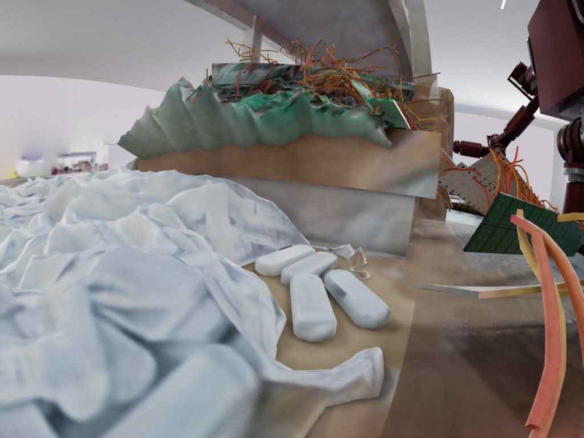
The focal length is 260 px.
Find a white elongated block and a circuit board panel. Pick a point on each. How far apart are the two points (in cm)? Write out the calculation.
White elongated block: pixel (311, 303), depth ~ 11.9 cm
Circuit board panel: pixel (477, 195), depth ~ 28.6 cm
Gap across the image ~ 25.6 cm
Depth gap = 28.6 - 11.9 = 16.7 cm
Distance = sqrt(gap across the image**2 + depth gap**2) = sqrt(25.6**2 + 16.7**2) = 30.6 cm
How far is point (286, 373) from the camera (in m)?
0.07
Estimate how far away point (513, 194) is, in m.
0.27
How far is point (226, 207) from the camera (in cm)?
19.5
